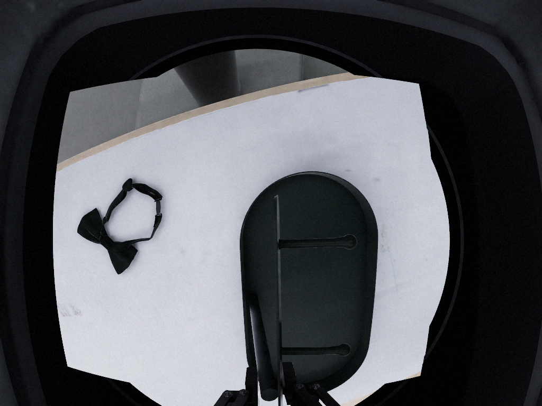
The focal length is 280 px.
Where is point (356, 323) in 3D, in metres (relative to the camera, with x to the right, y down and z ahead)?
(0.115, 0.162, 0.340)

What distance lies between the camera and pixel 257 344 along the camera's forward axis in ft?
0.678

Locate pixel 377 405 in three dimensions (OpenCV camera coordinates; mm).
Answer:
(6, 12, 12)

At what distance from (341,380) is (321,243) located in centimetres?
29.5

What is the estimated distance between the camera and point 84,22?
0.048ft

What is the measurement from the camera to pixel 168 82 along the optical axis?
2.345 feet

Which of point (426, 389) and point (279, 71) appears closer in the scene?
point (426, 389)

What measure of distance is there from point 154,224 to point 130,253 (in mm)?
59

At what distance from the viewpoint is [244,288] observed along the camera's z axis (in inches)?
12.71

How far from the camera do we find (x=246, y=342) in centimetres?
31.1

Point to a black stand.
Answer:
[327, 224]

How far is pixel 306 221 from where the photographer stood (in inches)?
12.85

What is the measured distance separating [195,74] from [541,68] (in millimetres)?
518

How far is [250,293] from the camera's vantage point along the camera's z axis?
1.080 ft

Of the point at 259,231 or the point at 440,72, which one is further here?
the point at 259,231

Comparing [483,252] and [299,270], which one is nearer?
[483,252]

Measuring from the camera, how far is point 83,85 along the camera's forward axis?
0.014 m

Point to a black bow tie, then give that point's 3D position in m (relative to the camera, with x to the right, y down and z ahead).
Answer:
(122, 257), at (-0.203, 0.075, 0.338)
